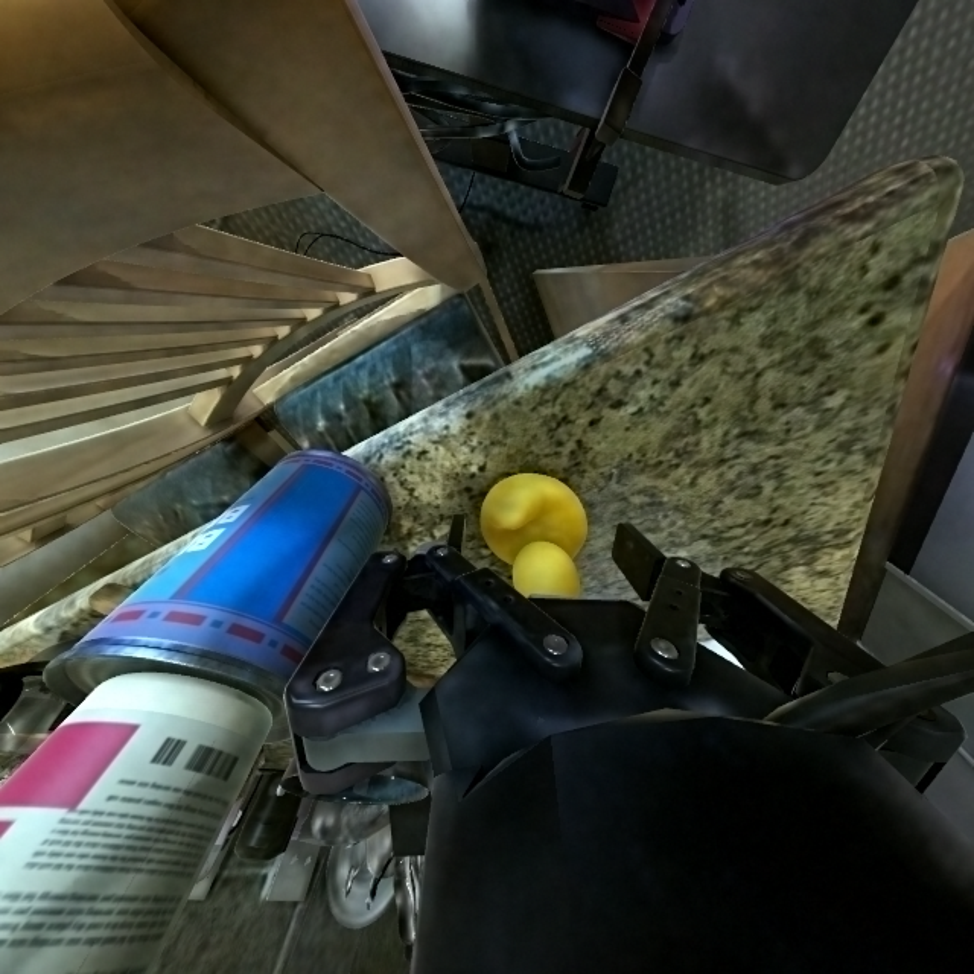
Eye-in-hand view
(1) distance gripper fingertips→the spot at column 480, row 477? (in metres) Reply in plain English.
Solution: The spot at column 480, row 477 sits 0.045 m from the gripper's fingertips.
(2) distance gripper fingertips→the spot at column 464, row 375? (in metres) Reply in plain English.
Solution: The spot at column 464, row 375 sits 0.362 m from the gripper's fingertips.
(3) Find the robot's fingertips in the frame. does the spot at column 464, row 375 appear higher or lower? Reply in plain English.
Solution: The spot at column 464, row 375 is higher in the frame.
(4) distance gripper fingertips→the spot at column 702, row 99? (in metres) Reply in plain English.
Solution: The spot at column 702, row 99 sits 0.369 m from the gripper's fingertips.
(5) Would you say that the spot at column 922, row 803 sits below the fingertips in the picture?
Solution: Yes.
